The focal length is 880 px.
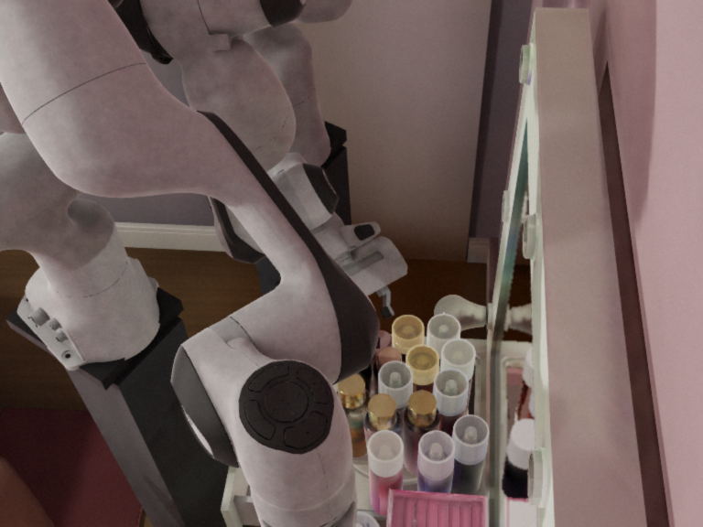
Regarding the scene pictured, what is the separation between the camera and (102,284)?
3.846 feet

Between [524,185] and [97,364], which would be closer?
[524,185]

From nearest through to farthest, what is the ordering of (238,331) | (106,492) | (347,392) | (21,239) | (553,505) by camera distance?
1. (553,505)
2. (238,331)
3. (21,239)
4. (347,392)
5. (106,492)

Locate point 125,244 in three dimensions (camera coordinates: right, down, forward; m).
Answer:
(-0.684, -0.057, 2.679)

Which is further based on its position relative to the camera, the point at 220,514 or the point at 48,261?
the point at 220,514

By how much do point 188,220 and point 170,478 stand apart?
3.854 ft

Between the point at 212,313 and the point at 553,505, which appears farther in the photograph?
the point at 212,313

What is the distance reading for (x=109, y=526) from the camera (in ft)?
6.943

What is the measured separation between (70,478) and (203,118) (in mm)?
1723

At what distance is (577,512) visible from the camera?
24.70 inches

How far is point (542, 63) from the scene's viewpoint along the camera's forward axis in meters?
0.934

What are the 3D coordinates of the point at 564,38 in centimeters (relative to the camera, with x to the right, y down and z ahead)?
(23.1, -24.4, 95.8)

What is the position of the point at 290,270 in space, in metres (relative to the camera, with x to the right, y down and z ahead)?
(-0.051, 0.006, 0.745)

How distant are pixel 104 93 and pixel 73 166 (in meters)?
0.060

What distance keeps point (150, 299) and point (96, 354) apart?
0.110 m

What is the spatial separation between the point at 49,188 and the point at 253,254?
0.333 metres

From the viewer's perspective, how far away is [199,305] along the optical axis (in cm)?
253.8

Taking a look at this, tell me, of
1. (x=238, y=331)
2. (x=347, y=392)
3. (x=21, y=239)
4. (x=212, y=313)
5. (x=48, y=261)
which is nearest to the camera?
(x=238, y=331)

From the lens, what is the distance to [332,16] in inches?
49.40

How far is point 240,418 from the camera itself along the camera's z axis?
63.3 centimetres

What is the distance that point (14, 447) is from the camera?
225.9cm

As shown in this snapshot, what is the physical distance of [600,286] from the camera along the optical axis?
0.751 metres

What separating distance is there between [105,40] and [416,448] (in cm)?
81.0
